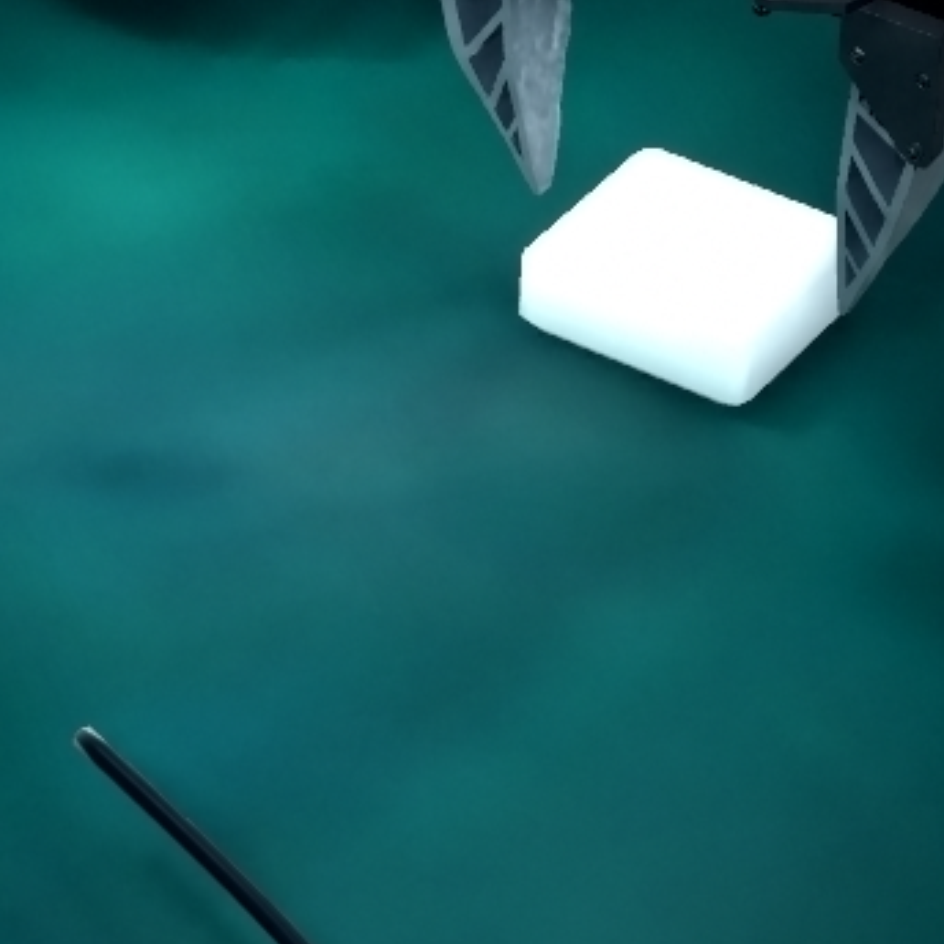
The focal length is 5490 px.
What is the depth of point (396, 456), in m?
1.155
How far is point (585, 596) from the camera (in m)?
1.119
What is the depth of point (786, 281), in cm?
117.2
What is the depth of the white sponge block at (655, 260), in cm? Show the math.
Physical size ≈ 6.2 cm
Opposite edges: (557, 220), (823, 329)
Size in the image = √((823 - 557)² + (329 - 220)²) = 287 px
Depth = focal length × physical size / size in the image = 5490 × 6.2 / 287 = 118.6 cm
